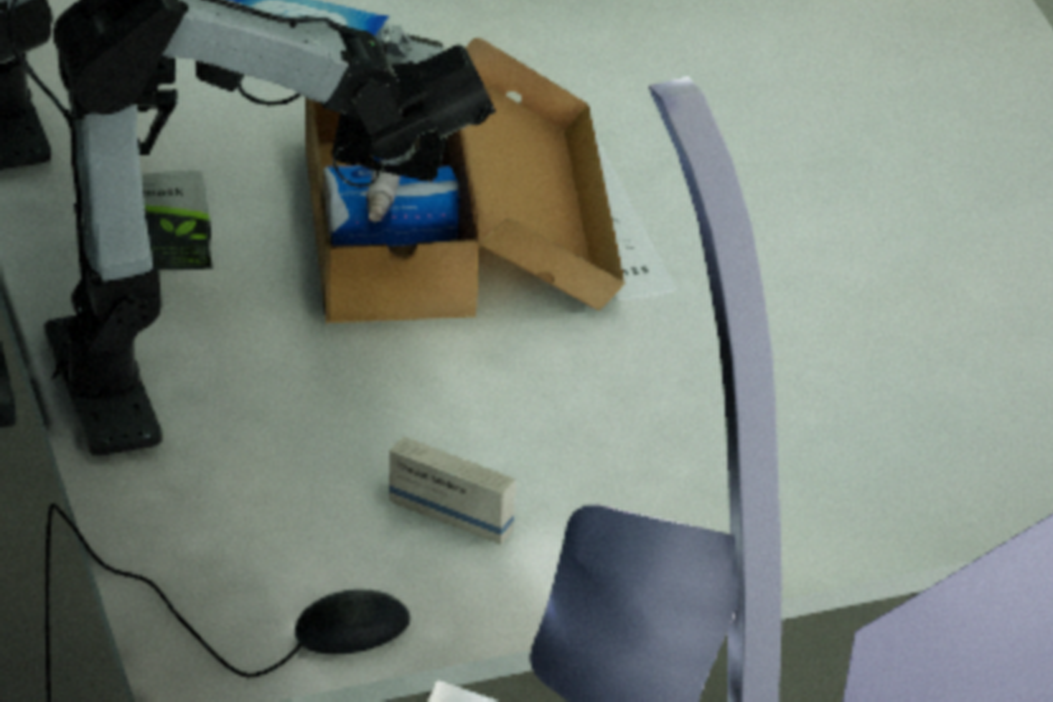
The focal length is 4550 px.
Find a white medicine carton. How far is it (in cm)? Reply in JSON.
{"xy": [487, 502], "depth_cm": 413.2}
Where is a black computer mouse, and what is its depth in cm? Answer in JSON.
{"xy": [337, 624], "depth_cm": 401.6}
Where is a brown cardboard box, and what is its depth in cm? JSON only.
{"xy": [543, 209], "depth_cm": 450.5}
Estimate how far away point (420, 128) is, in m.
4.205
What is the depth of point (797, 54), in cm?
480.5
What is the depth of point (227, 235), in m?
4.507
